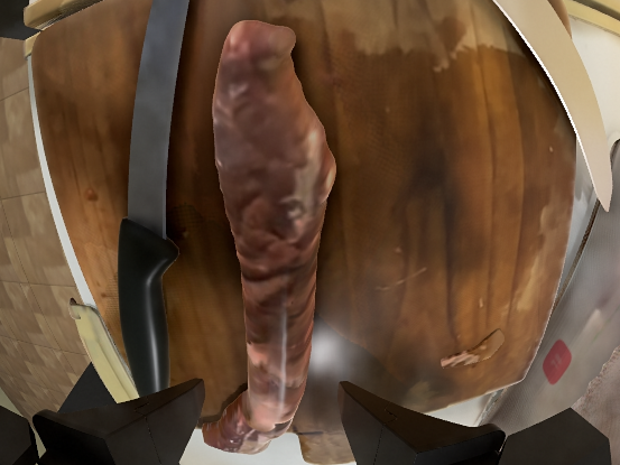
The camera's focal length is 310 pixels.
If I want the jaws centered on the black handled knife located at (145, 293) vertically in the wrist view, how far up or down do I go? 38mm up
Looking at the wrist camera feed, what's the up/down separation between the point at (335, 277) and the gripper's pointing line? 45mm up
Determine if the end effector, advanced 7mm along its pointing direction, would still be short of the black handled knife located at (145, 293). yes
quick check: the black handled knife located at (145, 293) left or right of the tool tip left
